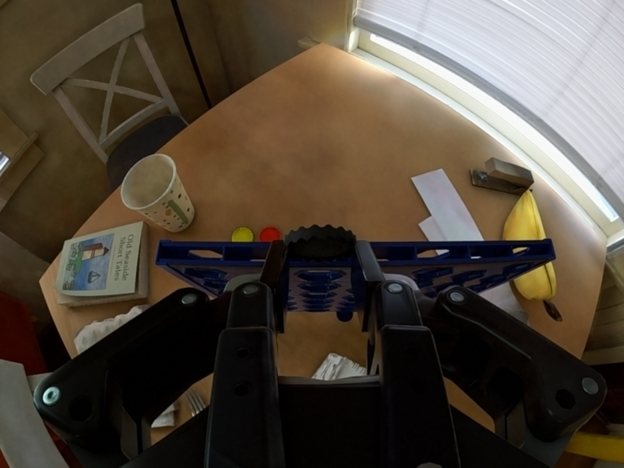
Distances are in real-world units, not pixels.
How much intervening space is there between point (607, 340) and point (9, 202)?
2392 millimetres

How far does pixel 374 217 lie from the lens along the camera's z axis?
42.3 cm

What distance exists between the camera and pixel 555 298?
1.184 ft

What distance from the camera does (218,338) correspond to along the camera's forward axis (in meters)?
0.07

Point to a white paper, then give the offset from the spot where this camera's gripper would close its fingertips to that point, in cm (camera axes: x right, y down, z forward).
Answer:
(451, 211), offset (22.9, -4.9, 29.9)

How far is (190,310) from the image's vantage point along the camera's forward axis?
7.0 cm

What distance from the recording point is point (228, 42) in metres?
0.97

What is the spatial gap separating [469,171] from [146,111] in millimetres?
1044

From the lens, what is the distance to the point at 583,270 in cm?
37.8

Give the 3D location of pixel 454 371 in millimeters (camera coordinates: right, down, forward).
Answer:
(45, 43, 72)

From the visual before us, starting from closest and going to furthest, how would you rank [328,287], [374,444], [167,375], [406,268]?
[374,444] < [167,375] < [406,268] < [328,287]

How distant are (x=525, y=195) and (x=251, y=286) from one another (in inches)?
20.05

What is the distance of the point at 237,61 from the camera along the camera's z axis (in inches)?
41.50

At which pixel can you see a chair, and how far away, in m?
(63, 67), 0.518 m

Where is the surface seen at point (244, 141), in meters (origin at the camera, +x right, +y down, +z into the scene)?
(-0.125, -0.171, 0.486)

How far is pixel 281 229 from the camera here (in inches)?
16.37

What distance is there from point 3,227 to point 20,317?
0.40 meters

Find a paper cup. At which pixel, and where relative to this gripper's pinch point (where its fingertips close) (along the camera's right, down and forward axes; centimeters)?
(146,183), offset (-25.4, -8.9, 24.2)

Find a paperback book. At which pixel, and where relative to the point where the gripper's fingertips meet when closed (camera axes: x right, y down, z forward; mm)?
(121, 258), offset (-301, 26, 239)

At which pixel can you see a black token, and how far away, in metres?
[320,249], 0.122 metres

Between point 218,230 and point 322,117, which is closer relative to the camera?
point 218,230

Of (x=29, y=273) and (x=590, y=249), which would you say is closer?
(x=590, y=249)
